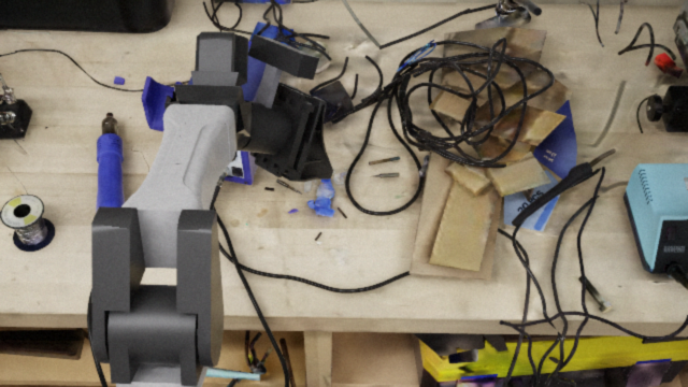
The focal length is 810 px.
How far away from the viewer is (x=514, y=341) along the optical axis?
3.722 ft

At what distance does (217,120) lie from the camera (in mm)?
741

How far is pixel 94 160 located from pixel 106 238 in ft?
2.028

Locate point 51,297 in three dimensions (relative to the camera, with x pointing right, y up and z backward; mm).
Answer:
(-378, -134, -1041)

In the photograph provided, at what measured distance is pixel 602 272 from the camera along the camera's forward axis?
1071 millimetres

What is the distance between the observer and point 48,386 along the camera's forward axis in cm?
161.4

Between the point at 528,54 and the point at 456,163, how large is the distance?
0.848ft

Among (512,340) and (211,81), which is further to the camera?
(512,340)

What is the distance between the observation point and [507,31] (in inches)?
51.94

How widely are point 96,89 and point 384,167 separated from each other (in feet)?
1.554

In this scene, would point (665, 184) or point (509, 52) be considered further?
point (509, 52)

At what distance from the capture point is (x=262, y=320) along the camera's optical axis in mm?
1019

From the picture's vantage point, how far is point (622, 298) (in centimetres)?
104.7

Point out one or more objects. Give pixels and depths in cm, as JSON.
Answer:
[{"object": "solder wire spool", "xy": [23, 208], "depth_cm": 106.7}]

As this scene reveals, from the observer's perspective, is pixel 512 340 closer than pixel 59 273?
No

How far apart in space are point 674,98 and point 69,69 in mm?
931

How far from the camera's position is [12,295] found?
1.043m

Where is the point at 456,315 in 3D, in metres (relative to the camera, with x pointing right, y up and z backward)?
(0.143, -0.156, -1.030)
